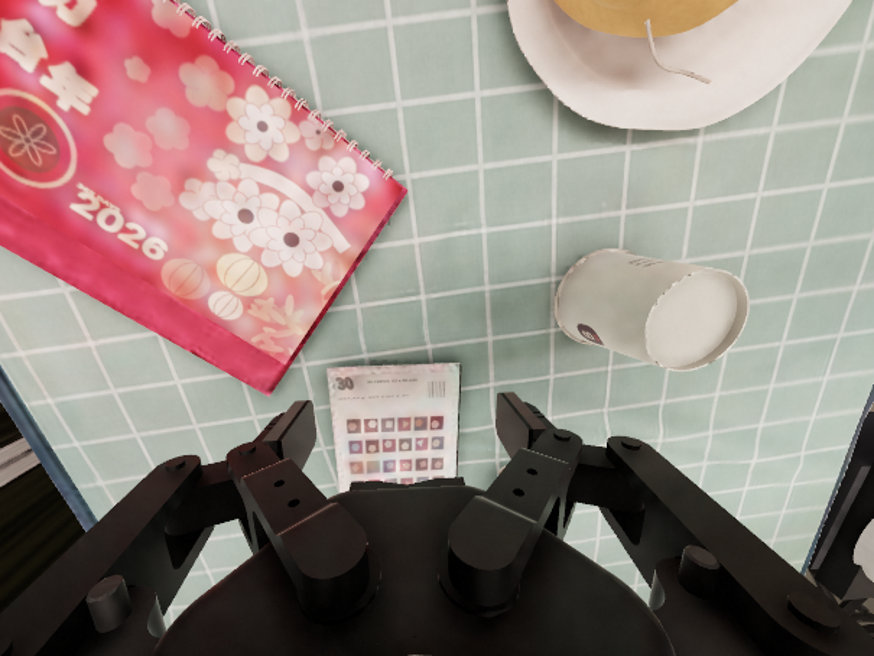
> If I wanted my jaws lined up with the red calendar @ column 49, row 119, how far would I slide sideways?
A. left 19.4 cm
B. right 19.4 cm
A
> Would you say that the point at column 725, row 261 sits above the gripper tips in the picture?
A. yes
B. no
A
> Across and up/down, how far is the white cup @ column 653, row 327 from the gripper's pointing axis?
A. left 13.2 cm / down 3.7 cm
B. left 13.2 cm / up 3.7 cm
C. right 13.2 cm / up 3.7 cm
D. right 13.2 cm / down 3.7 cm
C
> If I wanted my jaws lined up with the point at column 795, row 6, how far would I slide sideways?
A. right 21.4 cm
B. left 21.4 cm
A
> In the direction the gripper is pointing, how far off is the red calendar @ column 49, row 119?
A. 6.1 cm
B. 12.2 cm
A
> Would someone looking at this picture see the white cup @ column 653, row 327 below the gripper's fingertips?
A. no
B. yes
A
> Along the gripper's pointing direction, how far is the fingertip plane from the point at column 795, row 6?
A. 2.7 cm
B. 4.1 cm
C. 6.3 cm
C
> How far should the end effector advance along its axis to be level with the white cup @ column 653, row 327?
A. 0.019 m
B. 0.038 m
A
